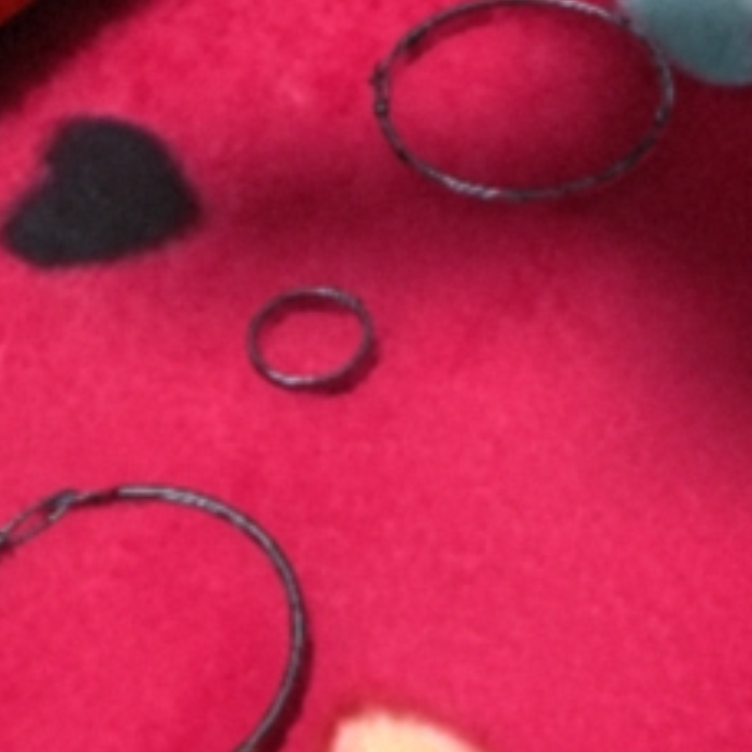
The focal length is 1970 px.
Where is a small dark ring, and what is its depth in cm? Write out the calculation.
Location: (310, 382)
Opposite edges: (246, 346), (374, 334)
Size in pixels = √((374 - 246)² + (346 - 334)²) = 129 px
True size ≈ 1.9 cm
Depth = focal length × true size / size in pixels = 1970 × 1.9 / 129 = 29.0 cm
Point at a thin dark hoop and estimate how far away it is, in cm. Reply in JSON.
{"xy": [290, 674], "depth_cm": 25.1}
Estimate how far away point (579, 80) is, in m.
0.334
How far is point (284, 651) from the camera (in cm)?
25.6
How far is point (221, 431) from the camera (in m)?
0.280
